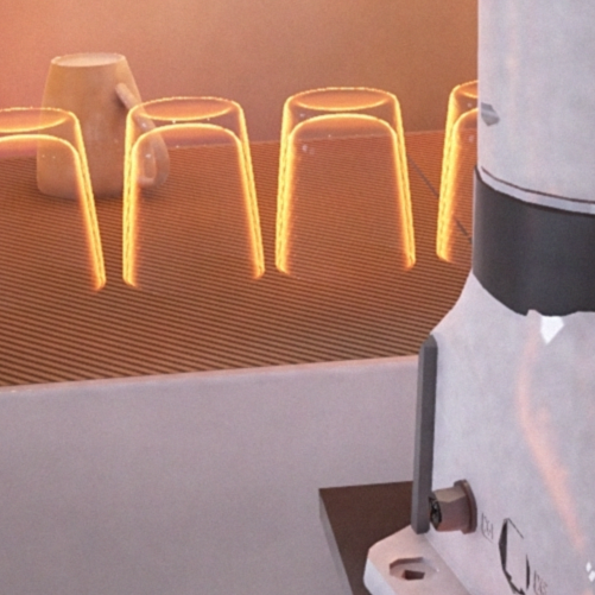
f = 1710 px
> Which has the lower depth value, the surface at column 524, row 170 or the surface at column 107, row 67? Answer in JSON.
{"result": "surface at column 524, row 170"}
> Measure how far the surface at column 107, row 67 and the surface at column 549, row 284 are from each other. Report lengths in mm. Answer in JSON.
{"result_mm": 641}
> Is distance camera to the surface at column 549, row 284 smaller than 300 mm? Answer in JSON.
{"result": false}
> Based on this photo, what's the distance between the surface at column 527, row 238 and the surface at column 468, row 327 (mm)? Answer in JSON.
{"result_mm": 47}
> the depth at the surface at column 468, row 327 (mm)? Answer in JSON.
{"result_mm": 539}
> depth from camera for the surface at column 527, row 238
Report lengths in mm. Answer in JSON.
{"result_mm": 503}
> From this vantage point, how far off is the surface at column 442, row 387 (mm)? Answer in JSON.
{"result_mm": 552}
